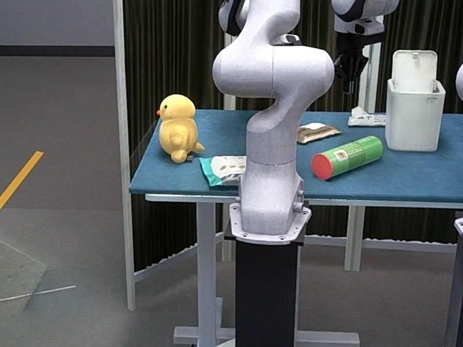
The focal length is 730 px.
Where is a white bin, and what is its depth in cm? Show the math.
Pixel: (418, 114)
Endpoints: (413, 150), (418, 50)
Apparent span = √((418 - 413)² + (150 - 50)²) = 100 px
Real span ≈ 28.3 cm
Distance from the camera = focal length · real span / apparent span = 730 · 28.3 / 100 = 206.6 cm
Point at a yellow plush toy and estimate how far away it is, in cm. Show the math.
Pixel: (177, 108)
Endpoints: (170, 95), (185, 159)
Apparent span = √((185 - 170)² + (159 - 95)²) = 66 px
Real span ≈ 17.6 cm
Distance from the camera = focal length · real span / apparent span = 730 · 17.6 / 66 = 194.7 cm
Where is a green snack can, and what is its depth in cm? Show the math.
Pixel: (363, 149)
Endpoints: (349, 143), (358, 166)
Apparent span = √((358 - 349)² + (166 - 143)²) = 25 px
Real span ≈ 6.5 cm
Distance from the camera = focal length · real span / apparent span = 730 · 6.5 / 25 = 189.8 cm
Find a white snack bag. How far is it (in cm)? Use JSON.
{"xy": [362, 120], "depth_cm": 220.3}
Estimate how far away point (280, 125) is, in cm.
155.1
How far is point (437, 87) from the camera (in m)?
2.019
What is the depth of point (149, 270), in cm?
259.4
